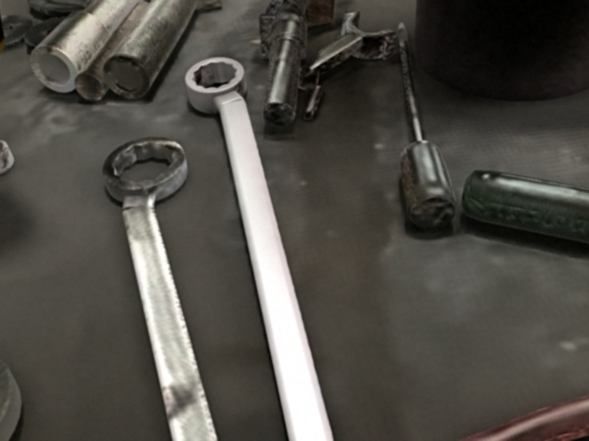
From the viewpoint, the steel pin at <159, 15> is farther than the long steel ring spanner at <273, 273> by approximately 14.3 centimeters.
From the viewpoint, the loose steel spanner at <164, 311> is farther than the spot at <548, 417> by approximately 5.3 centimeters.
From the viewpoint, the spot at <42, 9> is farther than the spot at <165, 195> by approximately 14.9 centimeters.
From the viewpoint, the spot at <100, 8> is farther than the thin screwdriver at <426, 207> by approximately 14.1 centimeters.
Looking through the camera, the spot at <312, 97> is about 39.1 centimeters away.
